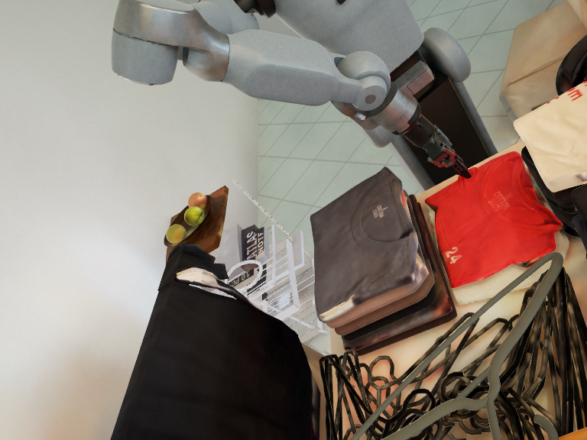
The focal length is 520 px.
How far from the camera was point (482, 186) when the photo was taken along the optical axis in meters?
0.976

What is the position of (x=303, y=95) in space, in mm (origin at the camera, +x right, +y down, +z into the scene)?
(15, -196, 820)

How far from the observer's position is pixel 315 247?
3.221ft

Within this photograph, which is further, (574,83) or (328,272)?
(574,83)

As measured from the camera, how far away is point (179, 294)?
1130 millimetres

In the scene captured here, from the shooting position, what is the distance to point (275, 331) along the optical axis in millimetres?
1222

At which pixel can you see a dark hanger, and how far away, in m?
(495,341), 0.763 m

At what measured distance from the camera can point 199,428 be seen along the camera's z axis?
0.942m

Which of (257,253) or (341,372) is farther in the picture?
(257,253)

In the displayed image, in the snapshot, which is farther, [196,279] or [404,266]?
[196,279]

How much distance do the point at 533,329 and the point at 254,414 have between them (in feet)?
1.905

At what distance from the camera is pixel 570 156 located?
0.720 meters

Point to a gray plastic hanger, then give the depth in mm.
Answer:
(442, 408), 672 mm

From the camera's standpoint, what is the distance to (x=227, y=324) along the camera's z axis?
1.133 metres

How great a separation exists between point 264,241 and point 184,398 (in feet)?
4.118

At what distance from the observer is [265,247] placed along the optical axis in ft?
7.137

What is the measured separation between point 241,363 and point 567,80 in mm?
1133

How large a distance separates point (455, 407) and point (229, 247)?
1704mm

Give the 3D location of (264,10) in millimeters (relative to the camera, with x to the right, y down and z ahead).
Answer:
(-57, -407, 1015)
